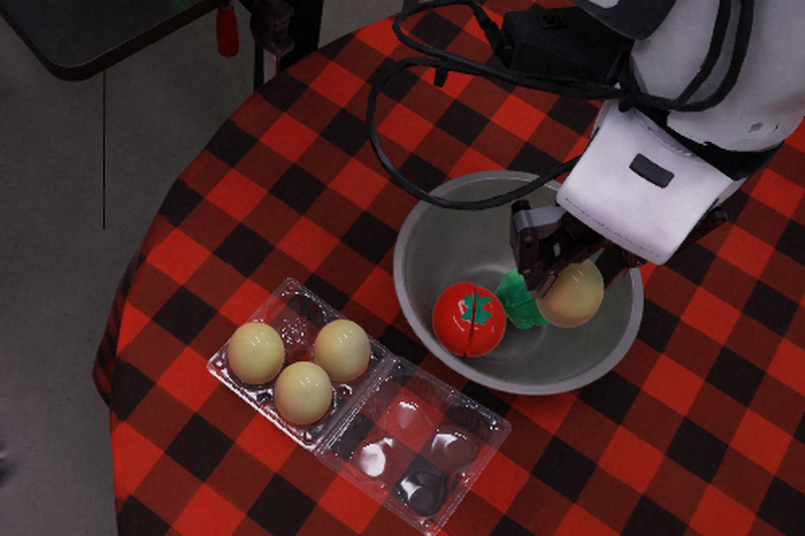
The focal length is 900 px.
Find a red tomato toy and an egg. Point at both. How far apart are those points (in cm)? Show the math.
Red tomato toy: at (486, 328), depth ≈ 72.0 cm
Egg: at (334, 341), depth ≈ 68.3 cm
Offset in the image plane ≈ 12.3 cm
Depth offset = 72.0 − 68.3 = 3.7 cm
Distance = √(offset in the image plane² + depth offset²) = √(12.3² + 3.7²) = 12.8 cm
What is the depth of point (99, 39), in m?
0.755
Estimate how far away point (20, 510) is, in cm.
141.4
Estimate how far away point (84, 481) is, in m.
1.440
